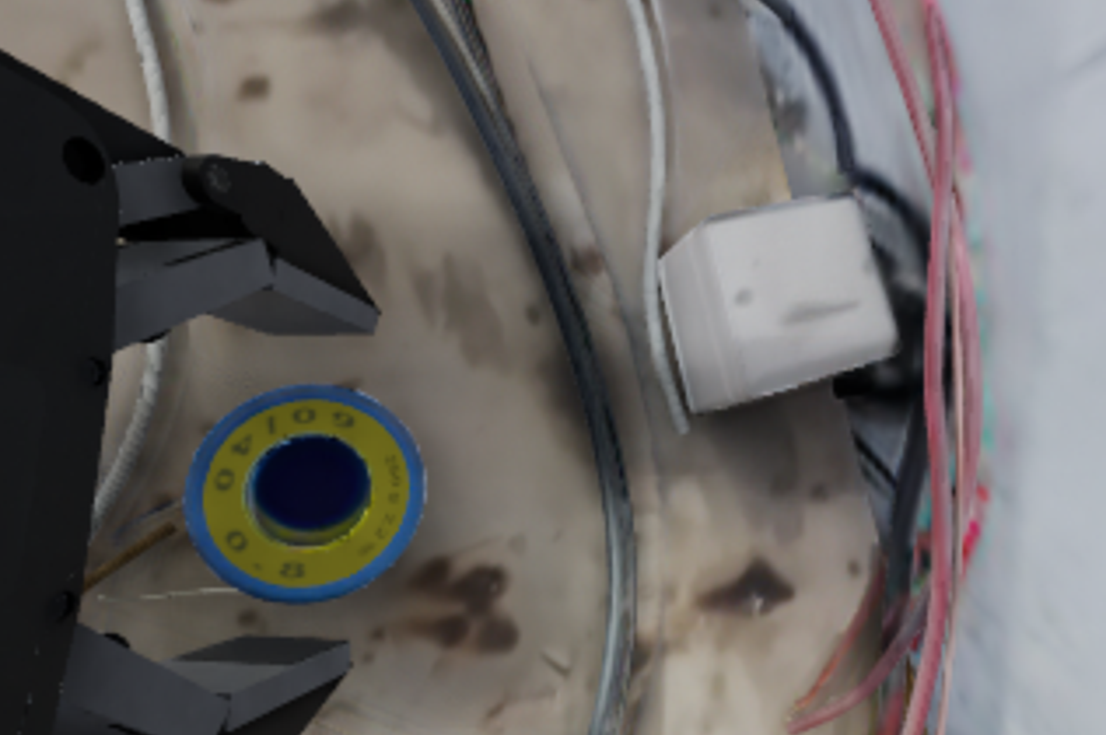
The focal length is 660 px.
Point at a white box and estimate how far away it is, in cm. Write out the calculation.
Location: (796, 288)
Edge pixels: (671, 325), (877, 263)
Size in pixels = √((877 − 671)² + (325 − 263)²) = 215 px
Physical size ≈ 6.9 cm
Distance = focal length × physical size / size in pixels = 660 × 6.9 / 215 = 21.2 cm
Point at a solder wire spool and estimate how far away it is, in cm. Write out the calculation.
Location: (341, 502)
Edge pixels: (304, 385), (304, 605)
Size in pixels = 605 − 385 = 220 px
Physical size ≈ 4.8 cm
Distance = focal length × physical size / size in pixels = 660 × 4.8 / 220 = 14.4 cm
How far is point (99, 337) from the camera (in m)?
0.072
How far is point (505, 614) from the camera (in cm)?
19.8
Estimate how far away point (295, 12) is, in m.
0.200
